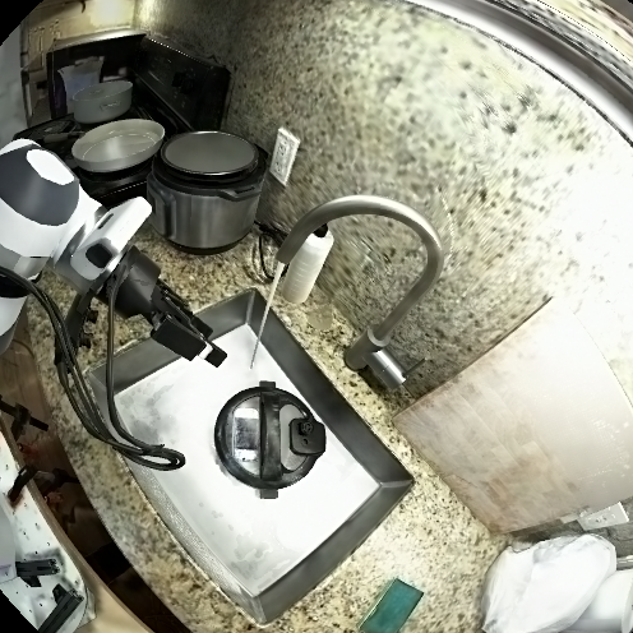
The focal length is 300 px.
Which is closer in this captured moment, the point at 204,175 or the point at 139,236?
the point at 204,175

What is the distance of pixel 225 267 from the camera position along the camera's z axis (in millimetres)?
625

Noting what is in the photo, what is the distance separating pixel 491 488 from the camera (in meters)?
0.418

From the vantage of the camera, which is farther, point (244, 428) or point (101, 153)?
point (101, 153)

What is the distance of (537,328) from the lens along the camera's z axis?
0.313 m

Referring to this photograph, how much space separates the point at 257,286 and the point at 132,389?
1.202 ft

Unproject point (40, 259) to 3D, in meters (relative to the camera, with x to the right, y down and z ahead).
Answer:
(-0.207, -0.042, 0.152)

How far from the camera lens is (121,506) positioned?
1.061 ft

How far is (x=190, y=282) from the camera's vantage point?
57.8cm

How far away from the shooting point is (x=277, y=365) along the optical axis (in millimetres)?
703

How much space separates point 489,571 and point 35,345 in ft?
3.325

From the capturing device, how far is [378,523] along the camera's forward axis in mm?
431

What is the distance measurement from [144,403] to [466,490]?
68.6 cm

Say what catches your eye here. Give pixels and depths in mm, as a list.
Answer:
- white soap bottle (297, 275): 552 mm
- wooden cutting board (497, 442): 393 mm
- faucet spout (366, 202): 293 mm
- pale pan (116, 139): 673 mm

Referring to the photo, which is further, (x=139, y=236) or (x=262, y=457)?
(x=139, y=236)

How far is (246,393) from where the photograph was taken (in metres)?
0.599

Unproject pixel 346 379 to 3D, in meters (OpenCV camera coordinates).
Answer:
(0.058, 0.122, 0.565)

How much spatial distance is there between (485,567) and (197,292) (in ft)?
2.776
